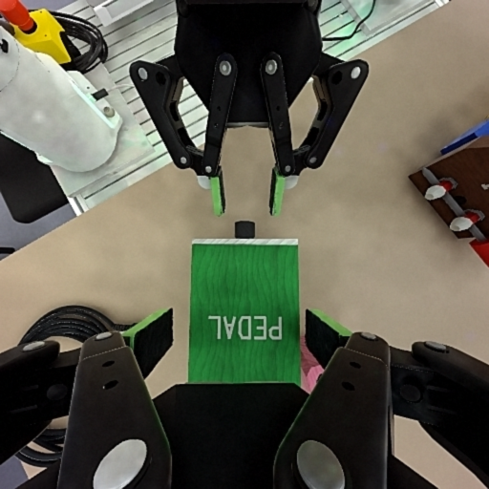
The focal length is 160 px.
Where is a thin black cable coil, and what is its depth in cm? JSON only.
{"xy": [43, 329], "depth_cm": 20.1}
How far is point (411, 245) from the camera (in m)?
0.22
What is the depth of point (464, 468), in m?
0.20
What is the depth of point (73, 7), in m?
0.40
